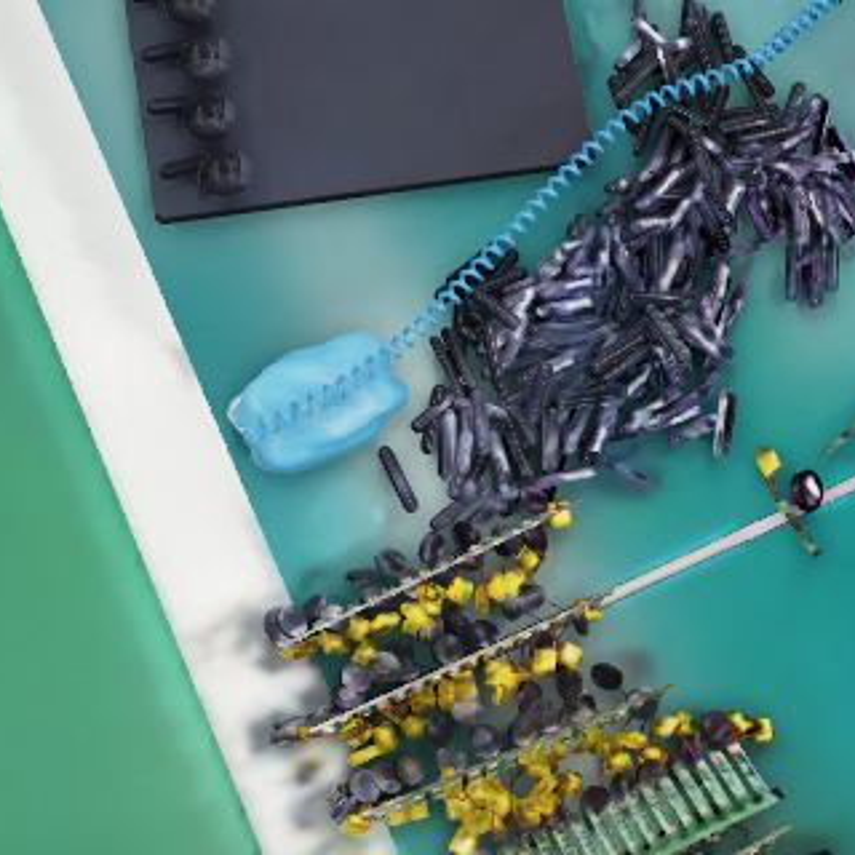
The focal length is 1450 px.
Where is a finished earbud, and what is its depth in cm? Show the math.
Location: (209, 62)
Opposite edges: (144, 58), (229, 58)
Size in pixels = 229 - 144 = 85 px
Physical size ≈ 3.6 cm
Distance from the camera = focal length × physical size / size in pixels = 1450 × 3.6 / 85 = 61.4 cm
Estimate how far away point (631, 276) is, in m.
0.591
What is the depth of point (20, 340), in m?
0.579
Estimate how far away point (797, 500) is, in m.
0.581
